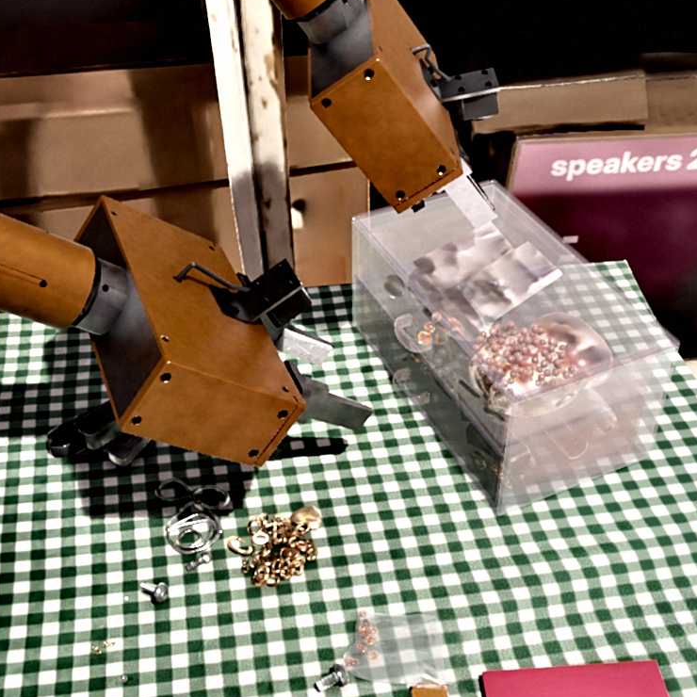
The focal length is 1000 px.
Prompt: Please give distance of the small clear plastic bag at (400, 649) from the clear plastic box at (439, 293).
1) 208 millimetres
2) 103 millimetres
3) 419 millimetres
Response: 1

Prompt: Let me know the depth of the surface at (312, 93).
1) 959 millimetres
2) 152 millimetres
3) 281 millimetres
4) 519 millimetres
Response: 4

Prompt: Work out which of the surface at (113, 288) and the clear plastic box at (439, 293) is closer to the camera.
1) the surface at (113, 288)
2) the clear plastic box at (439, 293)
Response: 1

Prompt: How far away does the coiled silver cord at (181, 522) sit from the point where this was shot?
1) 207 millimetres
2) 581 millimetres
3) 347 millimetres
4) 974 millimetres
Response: 2

